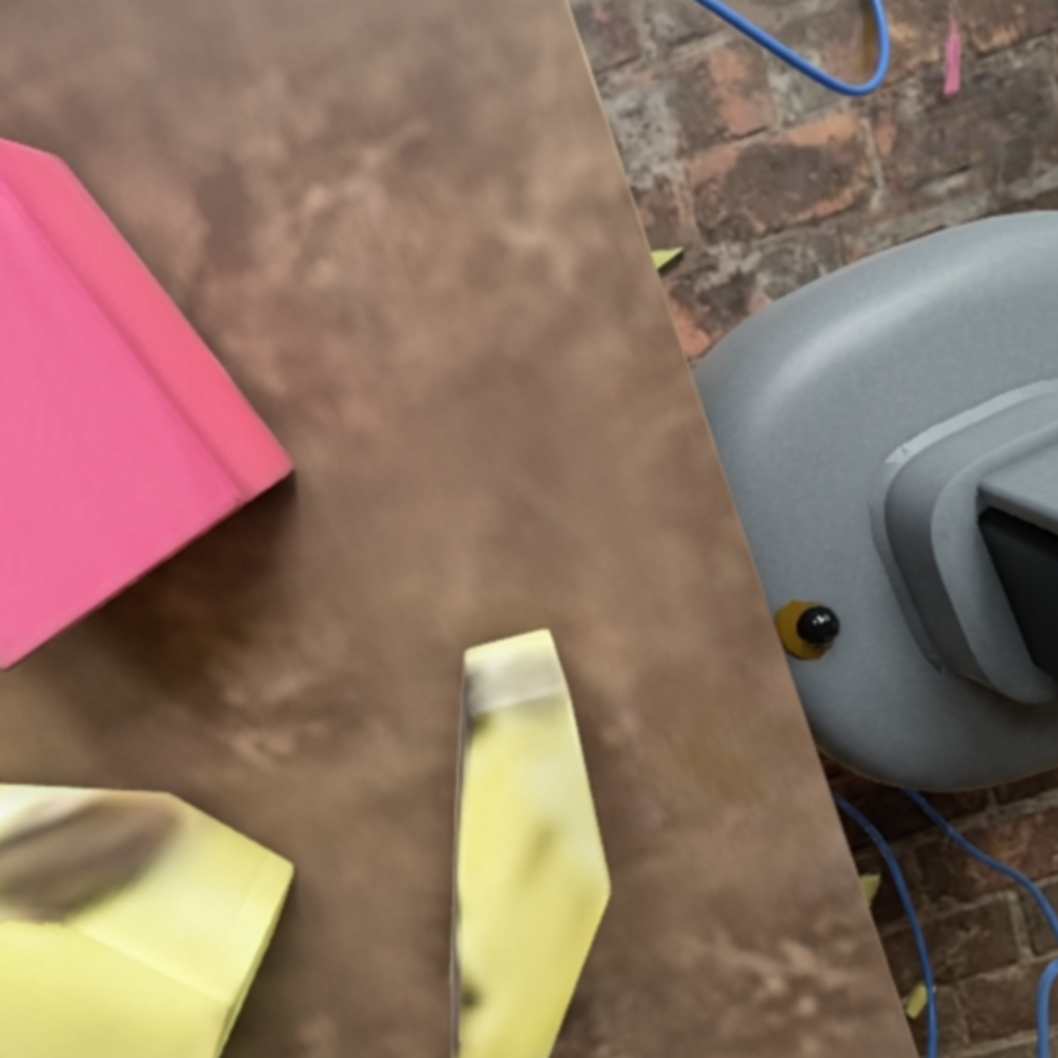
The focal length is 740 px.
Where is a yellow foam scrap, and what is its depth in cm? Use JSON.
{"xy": [531, 801], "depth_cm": 16.7}
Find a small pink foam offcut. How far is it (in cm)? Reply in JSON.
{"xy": [112, 442], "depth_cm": 15.0}
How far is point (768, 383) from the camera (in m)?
0.705
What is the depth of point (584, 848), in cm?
16.9
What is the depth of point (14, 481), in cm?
15.1
